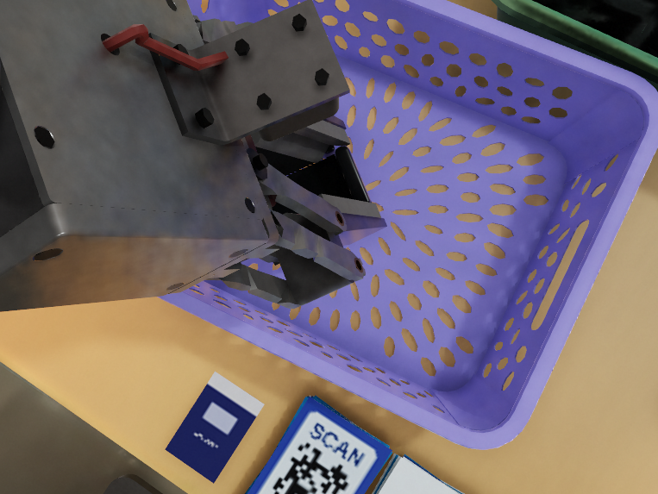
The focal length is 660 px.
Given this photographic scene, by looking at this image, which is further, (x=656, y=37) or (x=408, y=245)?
(x=408, y=245)

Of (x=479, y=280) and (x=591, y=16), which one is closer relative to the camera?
(x=591, y=16)

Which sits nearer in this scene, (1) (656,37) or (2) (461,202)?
(1) (656,37)

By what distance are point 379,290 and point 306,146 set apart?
10.1 cm

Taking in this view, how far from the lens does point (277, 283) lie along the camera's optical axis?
0.24 meters

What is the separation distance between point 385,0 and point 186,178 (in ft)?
0.71

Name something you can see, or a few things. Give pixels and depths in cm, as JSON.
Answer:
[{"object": "purple plastic basket", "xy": [619, 102], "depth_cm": 32.5}]

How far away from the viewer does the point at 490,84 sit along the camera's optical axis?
0.35m

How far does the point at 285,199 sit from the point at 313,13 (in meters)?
0.06

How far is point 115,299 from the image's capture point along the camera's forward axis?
6.71 inches

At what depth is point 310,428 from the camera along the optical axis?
1.110 ft

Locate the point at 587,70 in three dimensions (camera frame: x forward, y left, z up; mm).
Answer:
(318, -114, 78)

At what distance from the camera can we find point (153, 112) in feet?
0.50

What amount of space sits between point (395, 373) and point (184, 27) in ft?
0.74

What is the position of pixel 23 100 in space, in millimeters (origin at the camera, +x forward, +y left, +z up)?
(115, 54, 26)

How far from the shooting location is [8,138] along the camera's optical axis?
11.3 centimetres

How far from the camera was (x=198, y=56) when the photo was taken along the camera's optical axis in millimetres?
177

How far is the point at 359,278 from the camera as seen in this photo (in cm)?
23.7
